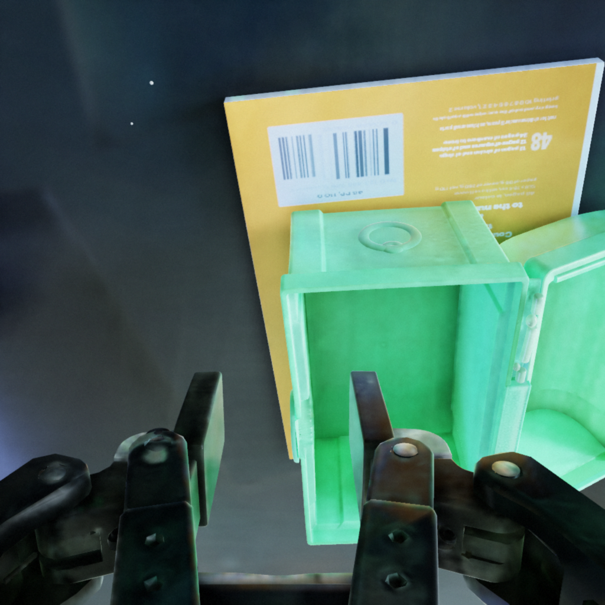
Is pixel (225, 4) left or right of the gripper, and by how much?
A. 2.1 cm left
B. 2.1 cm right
A.

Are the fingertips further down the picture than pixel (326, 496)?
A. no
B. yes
A.

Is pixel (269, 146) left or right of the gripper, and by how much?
0.8 cm left

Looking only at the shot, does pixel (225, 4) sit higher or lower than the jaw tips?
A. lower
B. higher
B.

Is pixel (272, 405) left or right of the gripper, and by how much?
1.1 cm left

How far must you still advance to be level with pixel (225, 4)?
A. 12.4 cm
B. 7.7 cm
B.

